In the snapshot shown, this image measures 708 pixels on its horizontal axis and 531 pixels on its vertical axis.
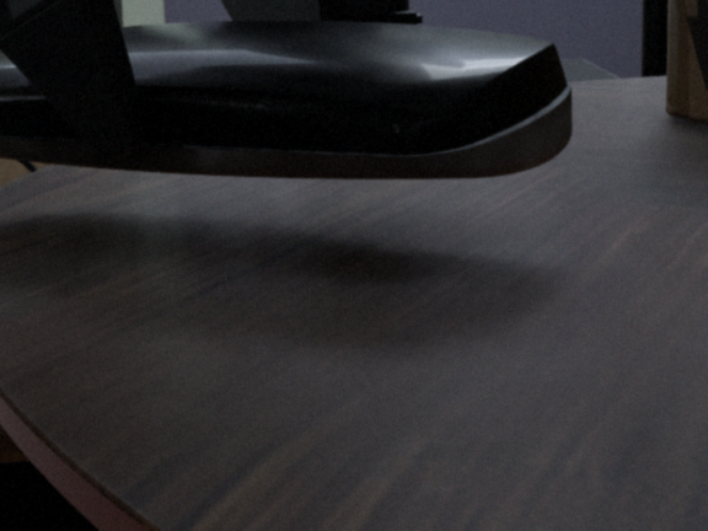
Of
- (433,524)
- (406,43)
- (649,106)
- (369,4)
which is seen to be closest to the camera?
(433,524)

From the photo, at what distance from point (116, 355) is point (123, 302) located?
1.52 inches

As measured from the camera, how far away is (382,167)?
12.02 inches

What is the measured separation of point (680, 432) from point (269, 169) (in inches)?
4.89

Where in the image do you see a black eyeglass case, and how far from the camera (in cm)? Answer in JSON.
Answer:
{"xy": [455, 76], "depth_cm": 30.7}

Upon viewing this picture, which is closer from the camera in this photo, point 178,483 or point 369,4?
point 178,483

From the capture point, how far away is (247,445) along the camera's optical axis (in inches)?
8.77

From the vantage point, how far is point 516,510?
0.196 meters

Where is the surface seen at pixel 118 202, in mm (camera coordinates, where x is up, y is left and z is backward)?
(17, 64, -419)

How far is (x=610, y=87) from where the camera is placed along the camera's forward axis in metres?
0.649

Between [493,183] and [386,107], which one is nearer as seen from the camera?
[386,107]

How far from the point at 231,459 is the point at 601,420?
55 mm

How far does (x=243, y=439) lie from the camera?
0.225m

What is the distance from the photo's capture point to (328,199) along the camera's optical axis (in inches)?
16.28

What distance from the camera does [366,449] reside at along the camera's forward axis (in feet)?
0.721

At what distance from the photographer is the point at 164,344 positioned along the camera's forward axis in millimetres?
277

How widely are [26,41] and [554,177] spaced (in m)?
0.168

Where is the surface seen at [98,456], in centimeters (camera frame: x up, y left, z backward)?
(-2.7, 3.6, -22.0)
